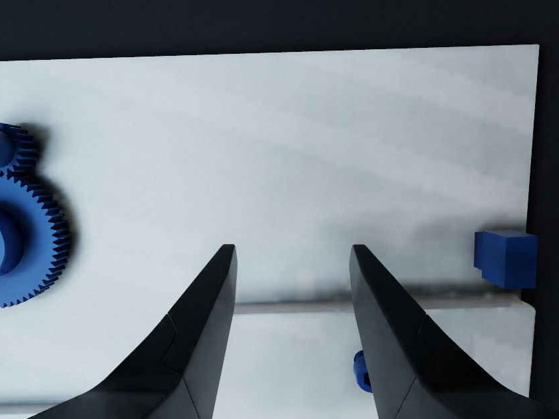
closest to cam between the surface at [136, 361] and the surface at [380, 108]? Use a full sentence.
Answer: Between the surface at [136, 361] and the surface at [380, 108], the one closer to the camera is the surface at [136, 361].
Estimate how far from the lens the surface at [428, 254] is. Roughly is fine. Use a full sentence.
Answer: The surface at [428, 254] appears at a camera distance of 16 cm.
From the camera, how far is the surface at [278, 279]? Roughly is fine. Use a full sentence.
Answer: The camera's distance to the surface at [278, 279] comes out to 16 cm.
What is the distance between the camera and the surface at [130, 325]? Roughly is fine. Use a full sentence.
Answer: The camera is separated from the surface at [130, 325] by 17 cm.
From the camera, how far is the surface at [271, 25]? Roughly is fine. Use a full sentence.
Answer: Seen from the camera, the surface at [271, 25] lies at a depth of 16 cm.
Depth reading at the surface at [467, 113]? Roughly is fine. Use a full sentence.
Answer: In camera coordinates, the surface at [467, 113] has a depth of 16 cm.
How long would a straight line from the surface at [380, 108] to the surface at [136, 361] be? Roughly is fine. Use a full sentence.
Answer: The direct distance between the surface at [380, 108] and the surface at [136, 361] works out to 13 cm.
